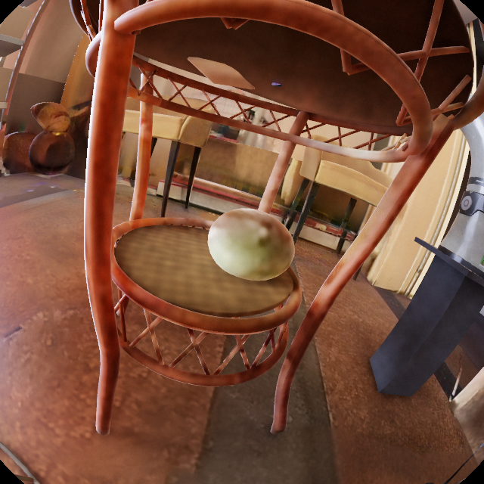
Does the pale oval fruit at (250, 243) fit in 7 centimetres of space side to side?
no

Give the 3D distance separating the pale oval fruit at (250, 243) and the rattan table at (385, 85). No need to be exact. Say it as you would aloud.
twenty-three centimetres

